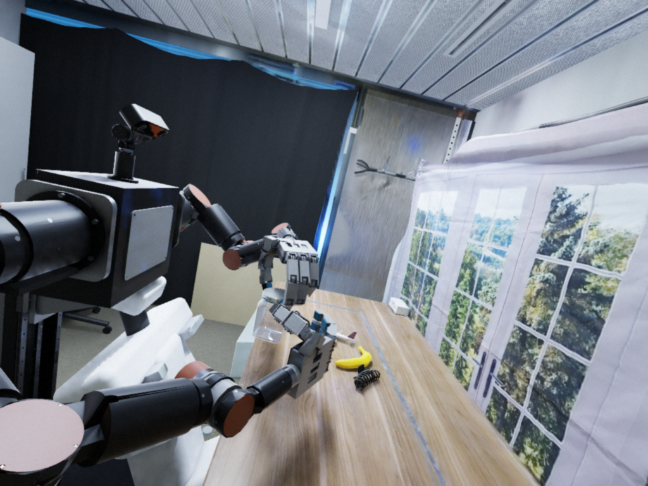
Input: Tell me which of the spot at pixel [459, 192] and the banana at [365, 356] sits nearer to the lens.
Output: That would be the banana at [365, 356].
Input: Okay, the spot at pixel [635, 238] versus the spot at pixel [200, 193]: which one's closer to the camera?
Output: Going with the spot at pixel [635, 238].
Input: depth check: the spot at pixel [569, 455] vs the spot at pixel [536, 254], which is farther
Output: My answer is the spot at pixel [536, 254].
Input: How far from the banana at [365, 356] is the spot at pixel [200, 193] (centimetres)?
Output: Approximately 91.7 cm.
